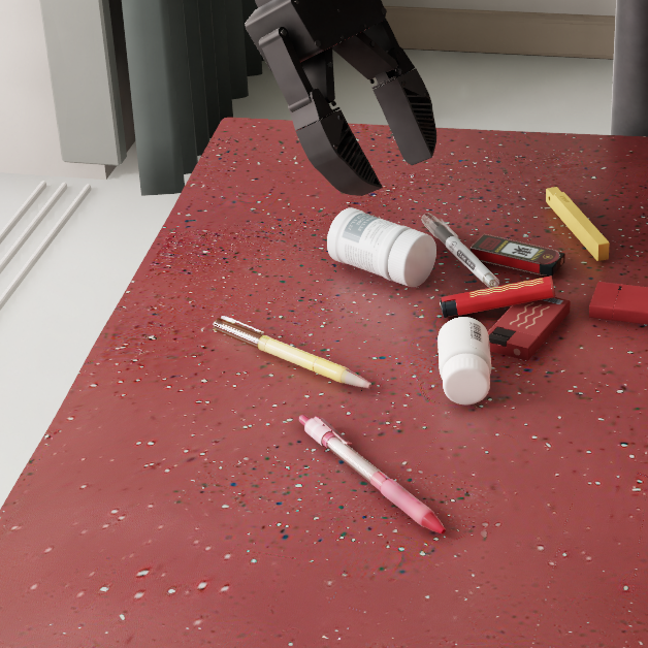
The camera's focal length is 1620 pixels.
Please determine how far apart the red pen seen at column 433, row 523 and the flat patterned box seen at column 548, row 264 are. Roughly is fine.

Around 0.31m

farther from camera: the flat patterned box seen at column 548, row 264 than the red pen seen at column 433, row 523? (Y/N)

Y

Are the camera and the large white pill bottle seen at column 362, row 229 separated by more than 0.7m? (Y/N)

Y

Please tell me the depth of point column 5, row 69 as seen from the camera. Roughly is fine.

Around 2.51m

Work out how far the flat dark red box seen at column 521, row 318 is from the camera's viewpoint. Roughly is fine.

Around 1.11m

Work out how far the yellow pen seen at column 252, row 339 is from the camera's viewpoint. Roughly is fine.

Around 1.10m

